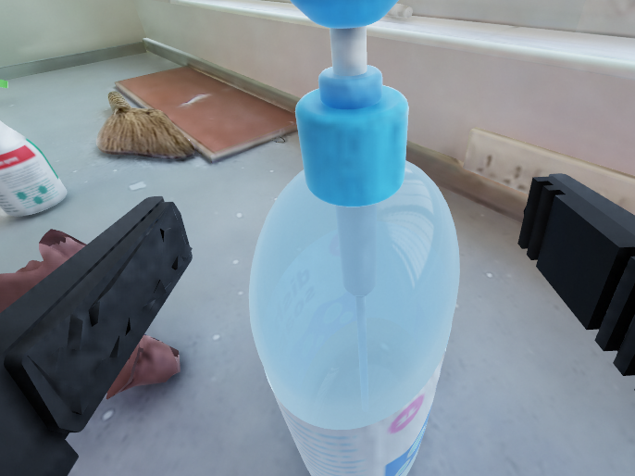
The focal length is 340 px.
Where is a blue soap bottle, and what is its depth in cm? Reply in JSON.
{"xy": [363, 351], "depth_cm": 9.8}
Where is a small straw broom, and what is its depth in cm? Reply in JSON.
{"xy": [115, 131], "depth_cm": 62.2}
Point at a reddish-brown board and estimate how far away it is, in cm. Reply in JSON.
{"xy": [197, 107], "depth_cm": 71.9}
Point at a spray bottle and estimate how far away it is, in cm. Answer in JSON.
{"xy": [17, 171], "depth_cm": 43.0}
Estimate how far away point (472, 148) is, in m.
0.415
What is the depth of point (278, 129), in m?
0.614
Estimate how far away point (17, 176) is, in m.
0.432
